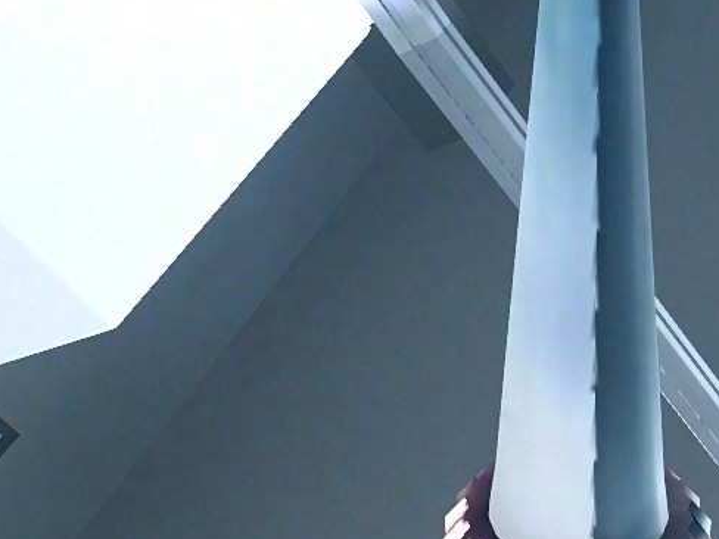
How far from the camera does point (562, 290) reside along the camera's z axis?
0.07 m

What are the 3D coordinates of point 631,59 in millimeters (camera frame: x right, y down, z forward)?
(14, -11, 64)

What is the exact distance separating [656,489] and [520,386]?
0.039 feet

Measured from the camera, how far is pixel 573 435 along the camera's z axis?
7.3 centimetres

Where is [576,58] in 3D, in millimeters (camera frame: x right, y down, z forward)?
(11, -11, 64)

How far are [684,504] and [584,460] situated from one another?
0.040ft

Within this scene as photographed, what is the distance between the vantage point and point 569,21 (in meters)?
0.06

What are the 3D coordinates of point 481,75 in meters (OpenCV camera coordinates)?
(0.108, -0.168, 1.103)

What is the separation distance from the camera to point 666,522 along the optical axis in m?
0.08

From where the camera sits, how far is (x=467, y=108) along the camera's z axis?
1.12m

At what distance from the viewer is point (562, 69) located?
64 millimetres

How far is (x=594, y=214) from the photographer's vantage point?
0.07 metres

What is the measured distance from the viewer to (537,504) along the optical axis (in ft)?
0.25

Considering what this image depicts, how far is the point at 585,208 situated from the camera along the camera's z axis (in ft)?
0.22
